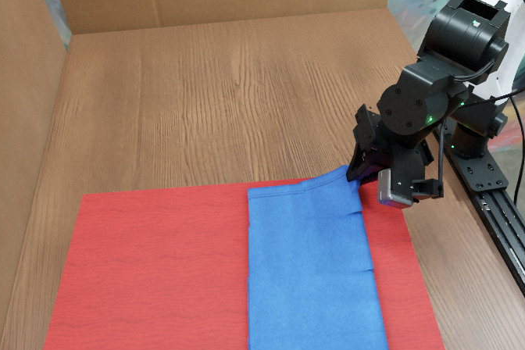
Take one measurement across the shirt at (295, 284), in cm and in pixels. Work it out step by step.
Actual span ≈ 16.0 cm
Edges: (247, 287), (374, 281)
Span in the image = √((374 - 247)² + (287 - 281)²) = 127 px
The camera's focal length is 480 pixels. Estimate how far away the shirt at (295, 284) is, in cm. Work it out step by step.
Depth = focal length · actual span / span in the image = 480 · 16.0 / 127 = 60.5 cm
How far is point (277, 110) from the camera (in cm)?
100.0
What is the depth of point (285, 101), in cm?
102.0
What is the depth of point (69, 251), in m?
0.64
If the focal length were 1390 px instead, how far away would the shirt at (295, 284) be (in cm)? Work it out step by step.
Depth = focal length · actual span / span in the image = 1390 · 16.0 / 127 = 175.1 cm
